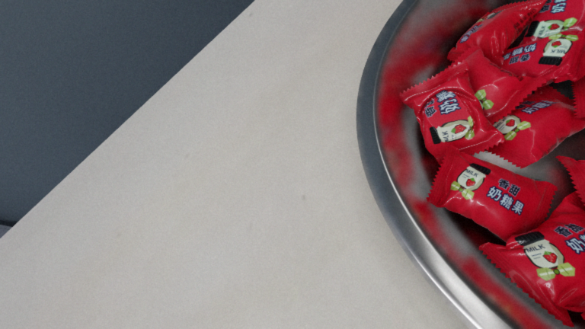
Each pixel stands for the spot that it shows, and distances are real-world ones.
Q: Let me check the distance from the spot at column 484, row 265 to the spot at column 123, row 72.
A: 0.648 m
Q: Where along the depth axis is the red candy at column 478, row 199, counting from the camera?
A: 0.102 m
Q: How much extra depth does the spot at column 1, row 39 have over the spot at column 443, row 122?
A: 0.304 m
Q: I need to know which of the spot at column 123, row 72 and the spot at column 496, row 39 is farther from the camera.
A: the spot at column 123, row 72
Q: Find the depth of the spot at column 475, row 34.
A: 0.136 m
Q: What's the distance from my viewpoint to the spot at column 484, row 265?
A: 0.095 m
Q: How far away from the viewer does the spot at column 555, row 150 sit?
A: 0.111 m
